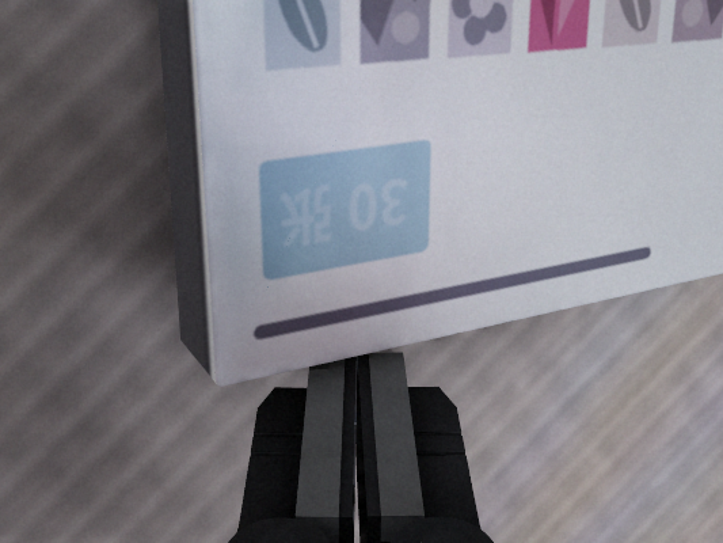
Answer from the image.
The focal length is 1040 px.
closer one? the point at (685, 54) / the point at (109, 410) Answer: The point at (685, 54) is in front.
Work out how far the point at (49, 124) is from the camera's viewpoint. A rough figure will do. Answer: The camera is 0.16m from the point at (49, 124).
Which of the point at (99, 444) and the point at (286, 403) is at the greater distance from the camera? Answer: The point at (99, 444).
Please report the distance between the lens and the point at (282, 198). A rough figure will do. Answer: Close to 0.13m.
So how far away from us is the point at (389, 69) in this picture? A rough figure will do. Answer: Its depth is about 0.13m.
